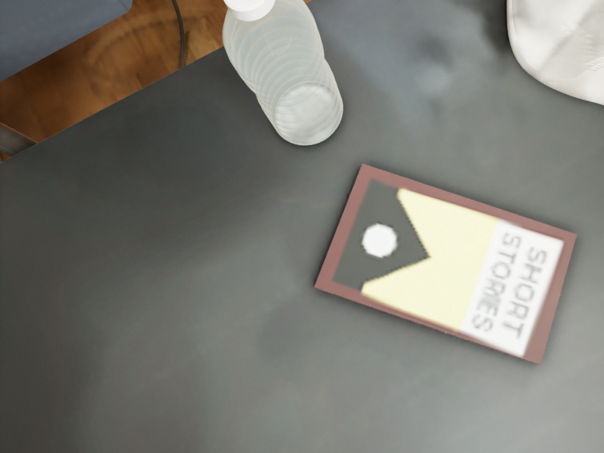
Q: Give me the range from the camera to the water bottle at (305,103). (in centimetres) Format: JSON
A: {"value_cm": 47.5}
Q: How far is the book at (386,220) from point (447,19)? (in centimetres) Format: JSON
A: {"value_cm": 18.8}
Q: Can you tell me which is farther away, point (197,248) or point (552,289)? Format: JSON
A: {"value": "point (197,248)"}
